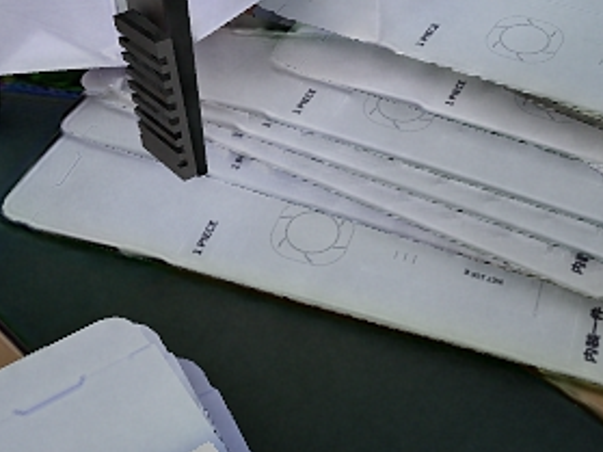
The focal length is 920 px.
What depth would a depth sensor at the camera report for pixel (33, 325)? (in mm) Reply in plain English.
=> 328 millimetres.
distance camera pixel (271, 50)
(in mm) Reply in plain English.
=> Roughly 409 millimetres.
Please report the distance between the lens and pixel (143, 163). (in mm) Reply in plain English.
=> Its depth is about 378 millimetres.
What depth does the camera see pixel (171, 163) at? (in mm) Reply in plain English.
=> Estimated at 235 millimetres.
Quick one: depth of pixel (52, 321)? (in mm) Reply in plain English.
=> Close to 330 millimetres.
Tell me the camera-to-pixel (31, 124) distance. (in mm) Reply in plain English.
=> It's about 410 millimetres away.
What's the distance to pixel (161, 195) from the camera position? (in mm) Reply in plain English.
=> Roughly 367 millimetres from the viewpoint.
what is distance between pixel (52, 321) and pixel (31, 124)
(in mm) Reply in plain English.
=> It's about 117 millimetres.
